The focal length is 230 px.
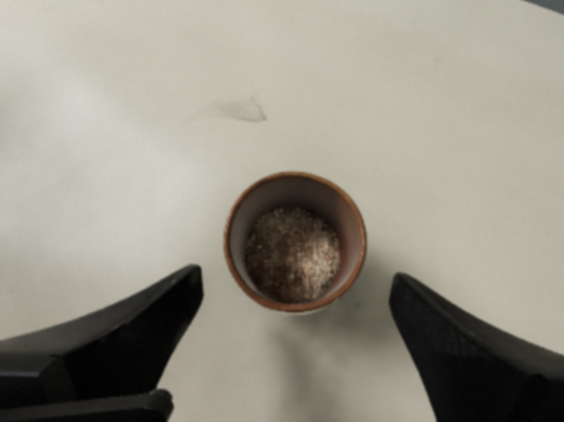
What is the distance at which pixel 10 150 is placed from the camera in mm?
215

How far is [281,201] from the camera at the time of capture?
5.90 inches

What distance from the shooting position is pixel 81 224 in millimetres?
191

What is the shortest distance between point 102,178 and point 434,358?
0.827 feet

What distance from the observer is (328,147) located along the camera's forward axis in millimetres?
209

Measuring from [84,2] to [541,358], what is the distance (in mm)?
450

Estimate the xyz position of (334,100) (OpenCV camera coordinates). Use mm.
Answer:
(57, -113, 228)

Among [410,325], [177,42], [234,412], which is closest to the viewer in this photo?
[410,325]

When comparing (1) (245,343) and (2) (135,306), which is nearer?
(2) (135,306)

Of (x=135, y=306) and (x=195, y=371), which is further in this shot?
(x=195, y=371)

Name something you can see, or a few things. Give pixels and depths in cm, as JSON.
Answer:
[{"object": "brown cup", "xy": [302, 263], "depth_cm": 14.2}]

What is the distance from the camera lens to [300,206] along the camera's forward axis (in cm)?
15.6

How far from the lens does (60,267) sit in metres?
0.180

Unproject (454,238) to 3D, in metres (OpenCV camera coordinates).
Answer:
(0.150, 0.023, 0.176)

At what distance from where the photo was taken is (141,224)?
0.189m

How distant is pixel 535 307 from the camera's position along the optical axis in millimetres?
155

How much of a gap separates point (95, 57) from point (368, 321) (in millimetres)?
353

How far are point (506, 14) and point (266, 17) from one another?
0.317 metres
